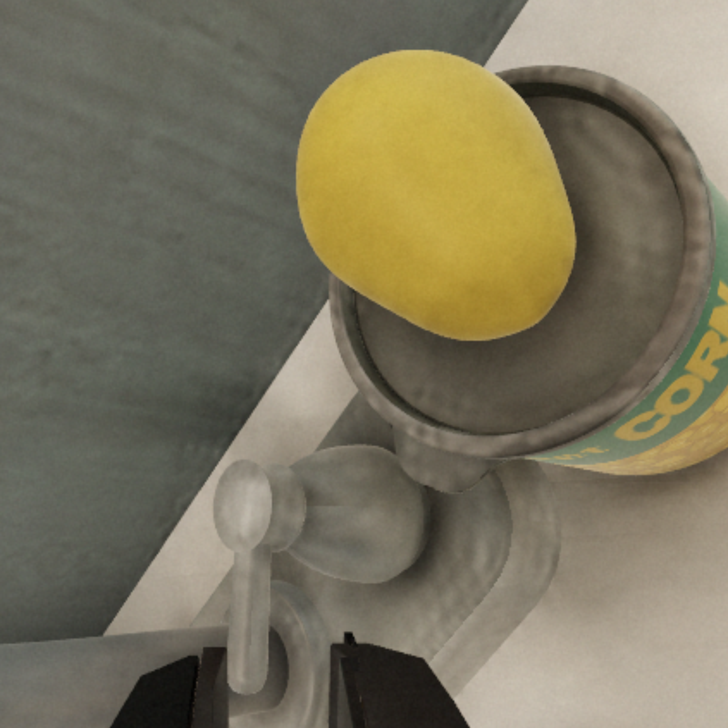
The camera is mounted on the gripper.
State how much farther from the camera the tap handle at pixel (320, 525) is than the surface at (317, 105). Round it. Don't use digits.

five centimetres

State how much farther from the camera the surface at (88, 228) is than the surface at (408, 138). Round it. Don't use digits.

seven centimetres

State how much farther from the camera the surface at (202, 630) is than the yellow lemon at pixel (422, 205). Round it. Don't use digits.

eight centimetres

State how much farther from the camera the surface at (403, 563) is than the surface at (364, 217). Round it. Don't use digits.

seven centimetres

How far away does the surface at (131, 245) sit from the point where this was shot? Round it. Don't use digits.

sixteen centimetres

